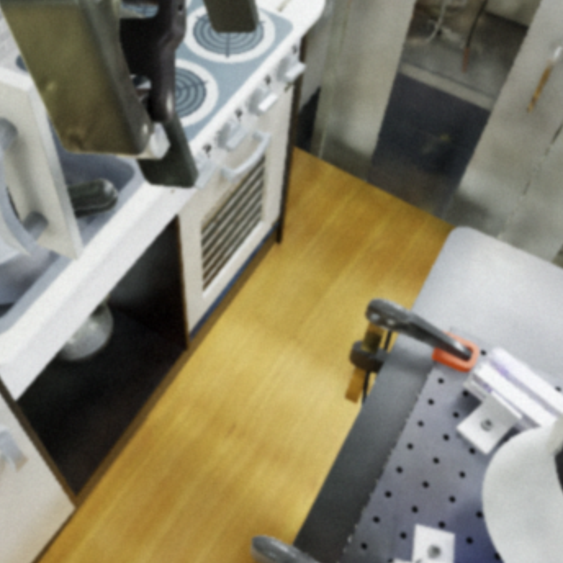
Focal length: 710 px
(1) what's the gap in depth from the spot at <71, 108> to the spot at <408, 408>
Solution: Around 48.5 cm.
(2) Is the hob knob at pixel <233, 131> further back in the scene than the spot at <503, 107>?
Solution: No.
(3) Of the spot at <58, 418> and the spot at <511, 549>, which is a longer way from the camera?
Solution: The spot at <58, 418>.
